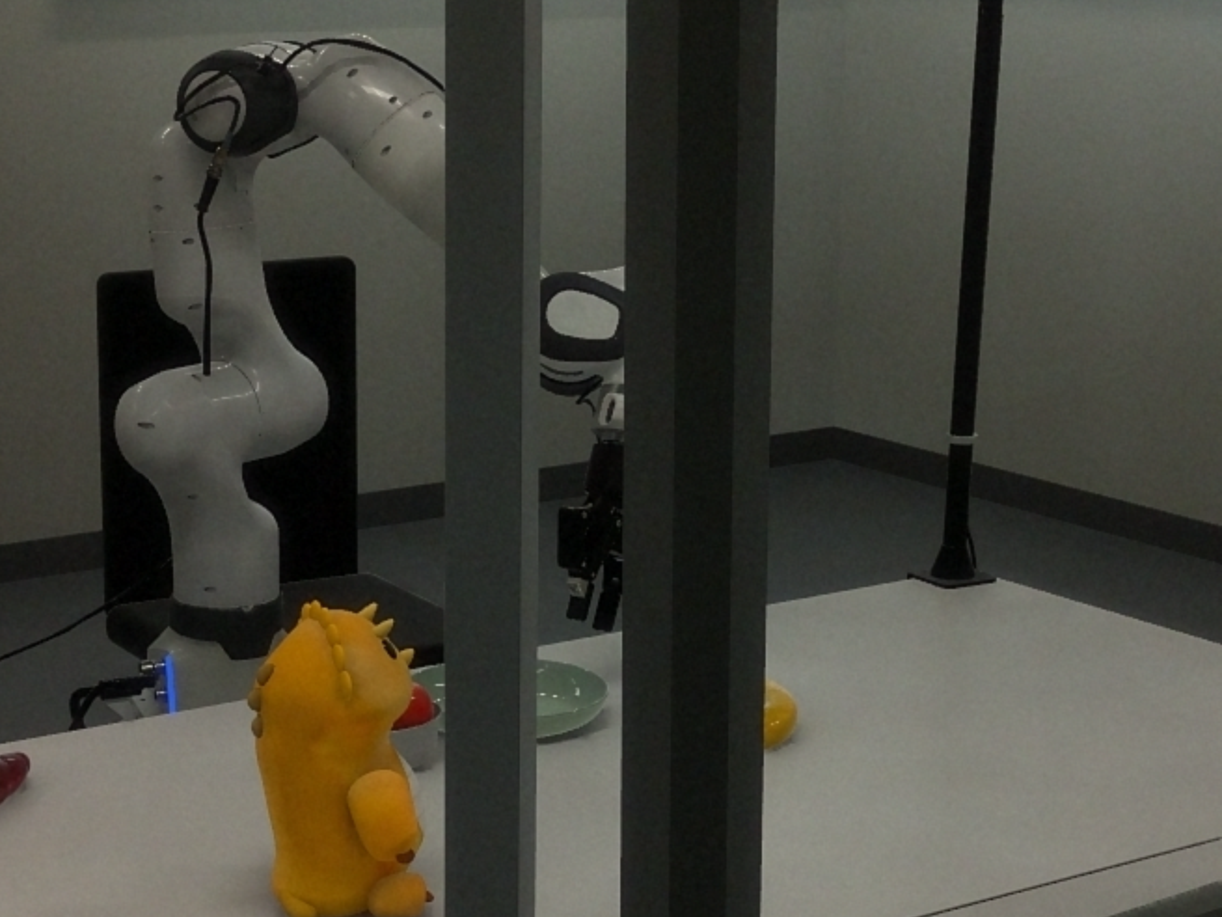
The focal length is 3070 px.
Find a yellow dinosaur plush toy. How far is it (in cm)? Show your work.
Position in the image: (323, 794)
Edges: (324, 607), (350, 914)
Apparent size = sqrt((350 - 324)**2 + (914 - 607)**2) = 308 px
True size ~ 23.7 cm
Depth = focal length * true size / apparent size = 3070 * 23.7 / 308 = 236.2 cm
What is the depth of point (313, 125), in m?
3.016
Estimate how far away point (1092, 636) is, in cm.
318.7
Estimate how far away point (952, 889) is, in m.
2.445
